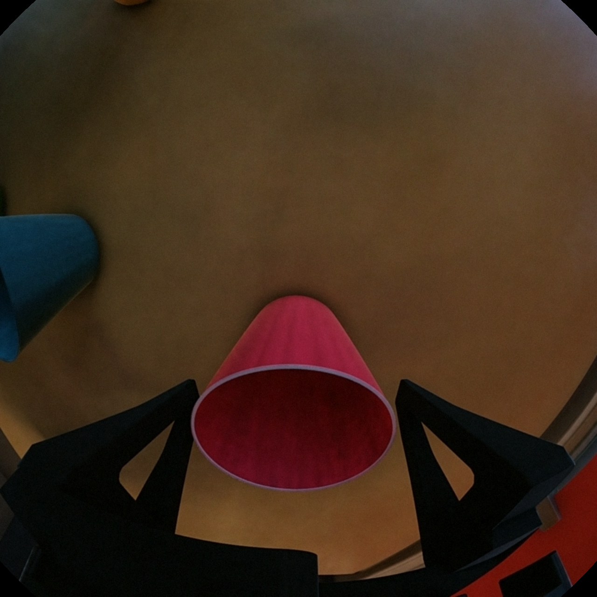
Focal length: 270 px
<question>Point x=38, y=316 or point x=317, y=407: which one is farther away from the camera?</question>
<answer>point x=317, y=407</answer>
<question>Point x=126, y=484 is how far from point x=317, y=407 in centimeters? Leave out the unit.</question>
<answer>35.6</answer>
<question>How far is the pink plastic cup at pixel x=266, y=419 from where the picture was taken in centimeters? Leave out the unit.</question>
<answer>14.1</answer>
